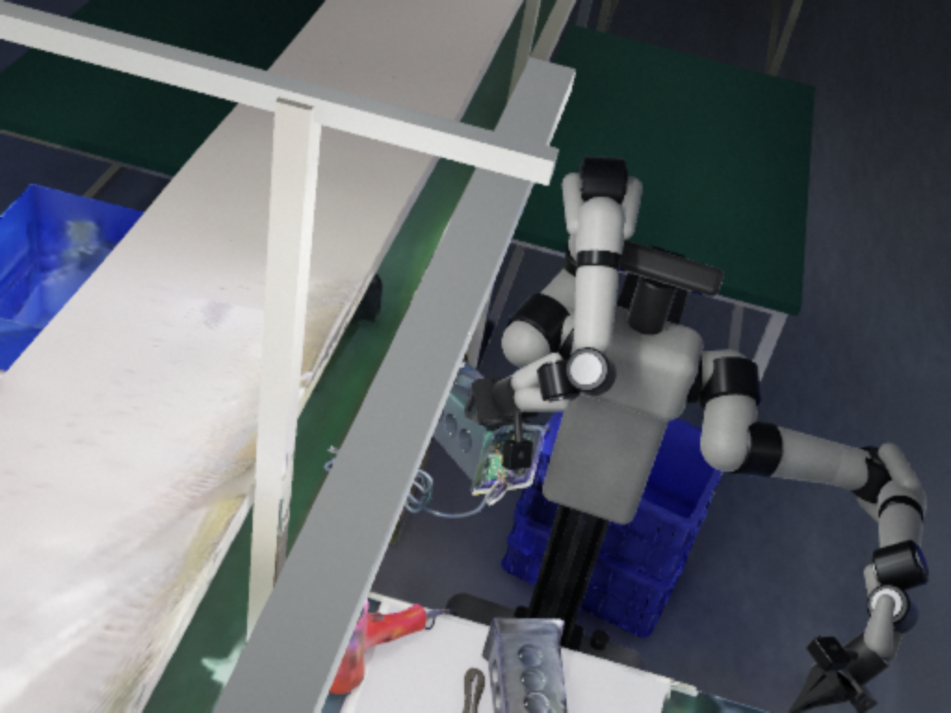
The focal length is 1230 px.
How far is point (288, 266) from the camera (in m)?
1.474
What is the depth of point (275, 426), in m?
1.649
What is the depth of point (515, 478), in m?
1.978
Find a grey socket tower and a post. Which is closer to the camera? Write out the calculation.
Grey socket tower: pixel (534, 680), depth ≈ 192.3 cm
Post: pixel (288, 329), depth ≈ 153.6 cm
Compare the depths: 153.6 < 192.3
Closer: post
